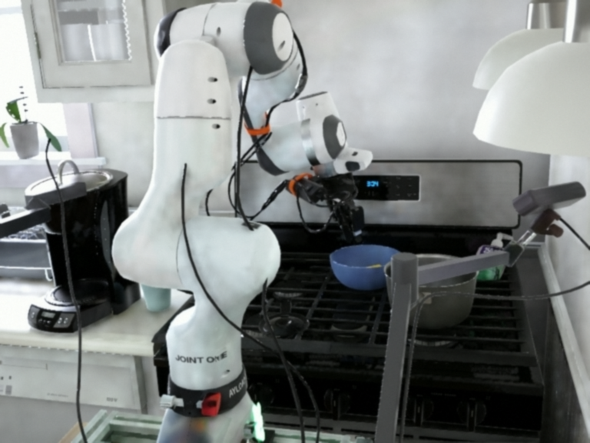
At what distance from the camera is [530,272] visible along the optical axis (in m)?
1.82

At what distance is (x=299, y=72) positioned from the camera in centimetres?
114.2

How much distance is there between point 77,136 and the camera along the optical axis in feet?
6.67

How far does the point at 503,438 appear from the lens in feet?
4.04

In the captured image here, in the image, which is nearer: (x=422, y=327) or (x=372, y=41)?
(x=422, y=327)

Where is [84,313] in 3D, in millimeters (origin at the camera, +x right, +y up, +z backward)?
(-470, -205, -1475)

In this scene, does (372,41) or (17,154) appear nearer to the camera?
(372,41)

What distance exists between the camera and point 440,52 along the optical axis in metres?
1.71

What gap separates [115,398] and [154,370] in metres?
0.12

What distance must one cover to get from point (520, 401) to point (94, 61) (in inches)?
47.94

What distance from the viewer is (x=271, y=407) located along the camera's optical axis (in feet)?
4.39

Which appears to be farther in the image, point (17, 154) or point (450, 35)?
point (17, 154)

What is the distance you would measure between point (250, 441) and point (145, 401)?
2.009 feet

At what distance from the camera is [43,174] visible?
6.892 ft

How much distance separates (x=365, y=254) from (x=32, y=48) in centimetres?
96.9

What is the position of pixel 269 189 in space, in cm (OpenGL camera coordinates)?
(-7.0, 8.6, -179.2)

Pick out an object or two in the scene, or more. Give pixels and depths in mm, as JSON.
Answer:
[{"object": "stove", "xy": [323, 321], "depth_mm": 1385}, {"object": "potted plant", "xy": [21, 137], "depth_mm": 2066}, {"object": "cabinet", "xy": [117, 54], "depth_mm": 1590}]

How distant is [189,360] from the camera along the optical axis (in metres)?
0.96
